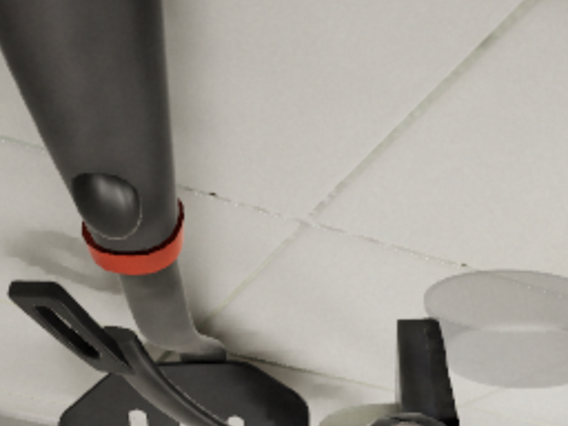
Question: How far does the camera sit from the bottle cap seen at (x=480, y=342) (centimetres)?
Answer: about 15.9 cm

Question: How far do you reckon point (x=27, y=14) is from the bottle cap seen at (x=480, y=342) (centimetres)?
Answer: about 8.6 cm

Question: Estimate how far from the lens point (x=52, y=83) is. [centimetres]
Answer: about 16.7 cm

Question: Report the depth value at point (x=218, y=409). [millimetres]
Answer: about 364 mm

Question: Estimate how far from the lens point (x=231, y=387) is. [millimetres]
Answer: about 358 mm

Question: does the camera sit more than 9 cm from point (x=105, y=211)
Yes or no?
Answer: yes

